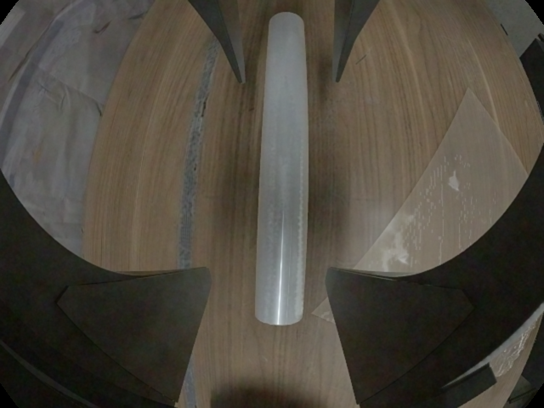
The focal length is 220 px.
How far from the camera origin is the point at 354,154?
19.6 centimetres

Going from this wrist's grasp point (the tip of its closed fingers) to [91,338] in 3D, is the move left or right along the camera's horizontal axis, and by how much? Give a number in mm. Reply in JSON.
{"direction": "left", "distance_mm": 35}

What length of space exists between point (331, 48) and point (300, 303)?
0.27 m

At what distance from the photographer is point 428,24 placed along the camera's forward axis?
0.18 meters

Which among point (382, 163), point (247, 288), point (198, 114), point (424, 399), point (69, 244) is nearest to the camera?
point (424, 399)

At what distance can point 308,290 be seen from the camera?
19.5 cm

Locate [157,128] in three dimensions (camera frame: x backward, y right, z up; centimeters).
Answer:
(-26.8, -15.7, 10.3)

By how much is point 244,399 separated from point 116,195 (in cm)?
33.4

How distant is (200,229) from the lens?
23.2 cm

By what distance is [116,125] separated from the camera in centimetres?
30.2

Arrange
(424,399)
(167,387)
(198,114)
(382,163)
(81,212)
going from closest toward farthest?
(424,399), (167,387), (382,163), (198,114), (81,212)

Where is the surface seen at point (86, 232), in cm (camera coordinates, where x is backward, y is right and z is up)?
(-30.3, -33.3, -5.1)

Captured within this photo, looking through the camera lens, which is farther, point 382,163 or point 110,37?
point 110,37

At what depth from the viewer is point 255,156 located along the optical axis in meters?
0.22

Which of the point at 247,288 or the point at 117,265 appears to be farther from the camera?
the point at 117,265

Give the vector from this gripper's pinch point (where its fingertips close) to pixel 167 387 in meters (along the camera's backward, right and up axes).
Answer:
(0.061, -0.035, -0.026)

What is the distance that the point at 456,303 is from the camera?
0.03 meters

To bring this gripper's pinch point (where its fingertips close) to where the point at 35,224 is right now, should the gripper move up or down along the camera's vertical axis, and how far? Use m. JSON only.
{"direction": "up", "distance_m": 0.035}

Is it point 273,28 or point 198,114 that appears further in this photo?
point 198,114

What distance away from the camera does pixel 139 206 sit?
263 millimetres

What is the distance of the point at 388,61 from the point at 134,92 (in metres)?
0.38

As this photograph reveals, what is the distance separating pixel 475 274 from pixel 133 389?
0.271 feet

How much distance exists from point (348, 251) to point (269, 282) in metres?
0.08

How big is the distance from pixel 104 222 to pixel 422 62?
49.2 cm

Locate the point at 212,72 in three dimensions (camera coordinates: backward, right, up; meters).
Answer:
(-0.253, -0.079, 0.173)

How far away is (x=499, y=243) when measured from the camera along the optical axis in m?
0.02

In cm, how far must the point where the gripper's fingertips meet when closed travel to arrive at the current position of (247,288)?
10.9
